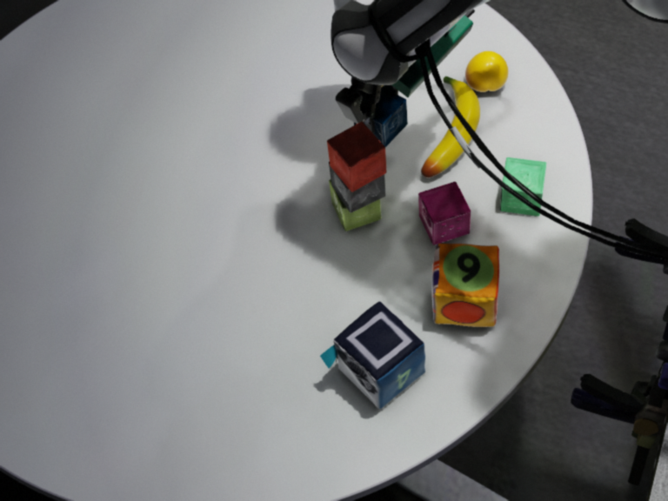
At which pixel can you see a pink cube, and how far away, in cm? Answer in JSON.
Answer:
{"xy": [437, 212], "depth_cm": 138.7}

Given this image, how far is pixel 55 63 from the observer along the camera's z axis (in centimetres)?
166.6

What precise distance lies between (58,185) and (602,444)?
112.6 cm

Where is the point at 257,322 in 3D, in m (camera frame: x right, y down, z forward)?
(-0.100, 0.093, 1.377)

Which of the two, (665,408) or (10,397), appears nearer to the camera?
(665,408)

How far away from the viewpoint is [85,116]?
159.8 centimetres

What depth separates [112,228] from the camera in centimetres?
147.9

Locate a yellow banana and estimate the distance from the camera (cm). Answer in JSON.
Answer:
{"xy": [449, 142], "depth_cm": 147.2}

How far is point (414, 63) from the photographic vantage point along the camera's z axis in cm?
127.6

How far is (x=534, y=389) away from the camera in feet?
6.85

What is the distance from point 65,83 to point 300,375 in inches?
25.07

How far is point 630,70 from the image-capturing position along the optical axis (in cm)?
251.7

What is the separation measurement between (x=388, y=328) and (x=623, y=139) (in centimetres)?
133.2

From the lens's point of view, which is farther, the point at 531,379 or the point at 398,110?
the point at 531,379

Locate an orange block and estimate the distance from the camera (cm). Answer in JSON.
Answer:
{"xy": [454, 300], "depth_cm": 129.3}

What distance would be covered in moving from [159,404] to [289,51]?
60.9 centimetres

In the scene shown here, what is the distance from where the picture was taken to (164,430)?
1303 millimetres

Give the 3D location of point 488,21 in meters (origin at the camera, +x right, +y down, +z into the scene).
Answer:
(0.238, -0.354, 1.640)

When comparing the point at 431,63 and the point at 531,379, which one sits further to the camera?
the point at 531,379

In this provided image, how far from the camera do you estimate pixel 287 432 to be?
50.70 inches

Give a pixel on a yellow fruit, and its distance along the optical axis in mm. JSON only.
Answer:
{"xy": [482, 67], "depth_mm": 1520}
